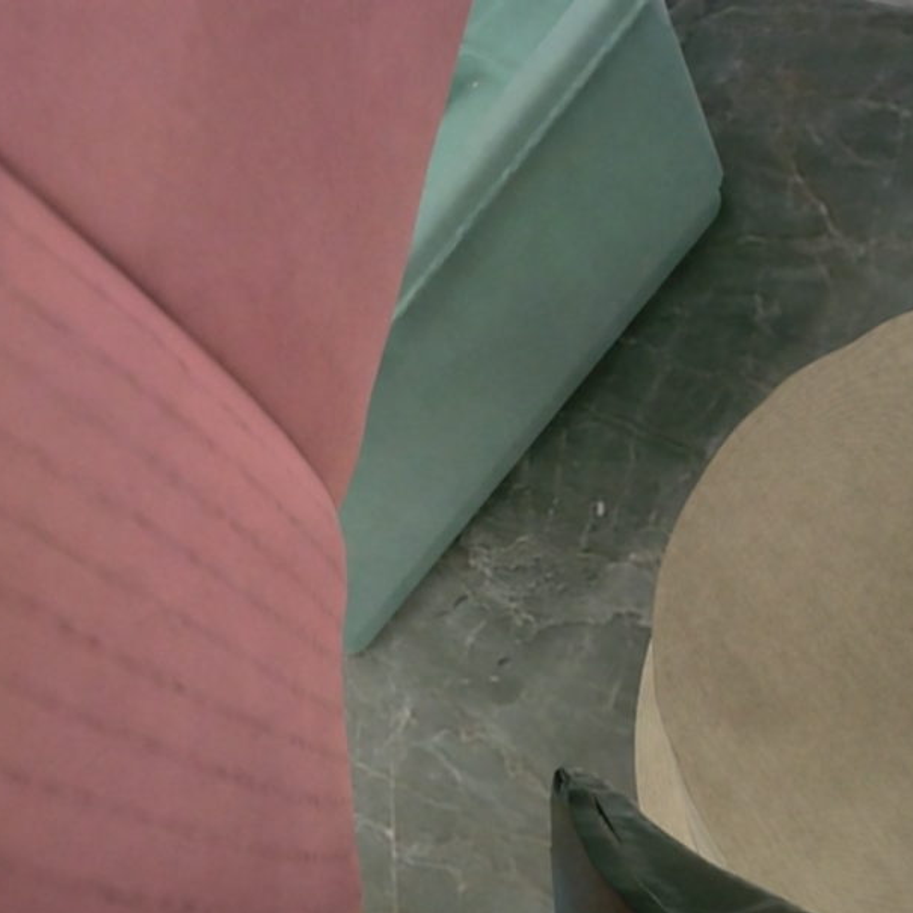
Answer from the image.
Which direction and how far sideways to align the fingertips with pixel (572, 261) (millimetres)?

55 to the right

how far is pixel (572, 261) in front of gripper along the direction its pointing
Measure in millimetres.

281

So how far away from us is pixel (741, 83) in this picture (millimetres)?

477

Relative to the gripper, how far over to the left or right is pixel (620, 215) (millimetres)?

72 to the right

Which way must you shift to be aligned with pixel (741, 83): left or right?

right

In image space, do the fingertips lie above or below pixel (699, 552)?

below

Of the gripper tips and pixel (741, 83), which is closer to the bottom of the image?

the gripper tips

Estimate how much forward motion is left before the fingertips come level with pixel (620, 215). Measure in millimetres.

294

